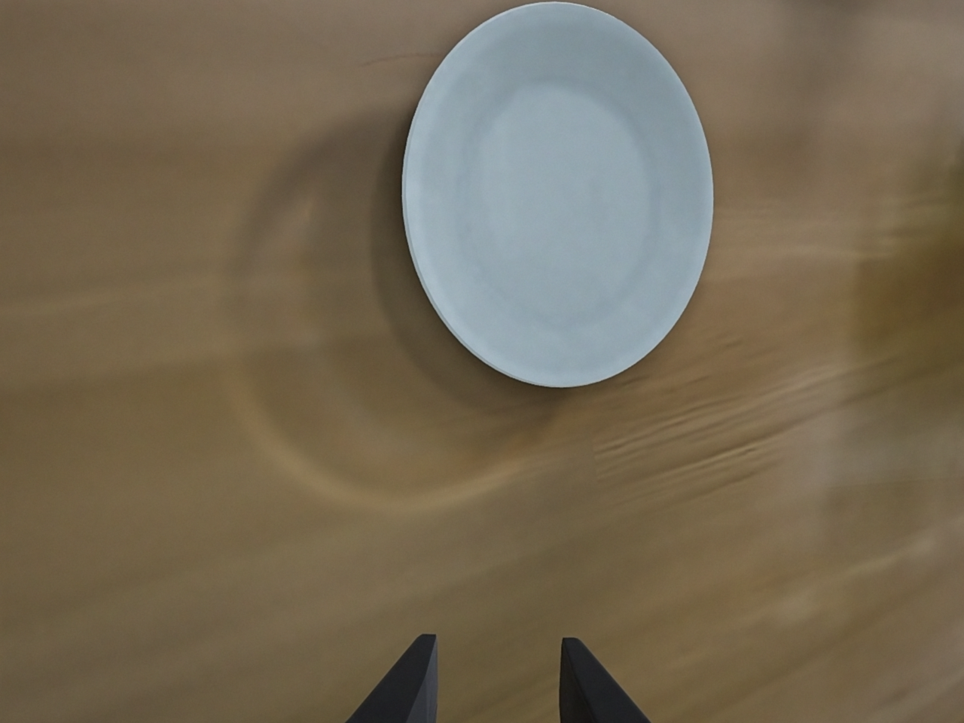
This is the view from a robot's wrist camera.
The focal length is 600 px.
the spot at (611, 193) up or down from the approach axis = up
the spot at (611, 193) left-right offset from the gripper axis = right 50 mm
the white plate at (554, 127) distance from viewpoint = 248 mm
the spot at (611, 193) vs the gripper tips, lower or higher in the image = higher
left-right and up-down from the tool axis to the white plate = right 23 mm; up 109 mm
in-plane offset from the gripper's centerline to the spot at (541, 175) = right 17 mm; up 90 mm
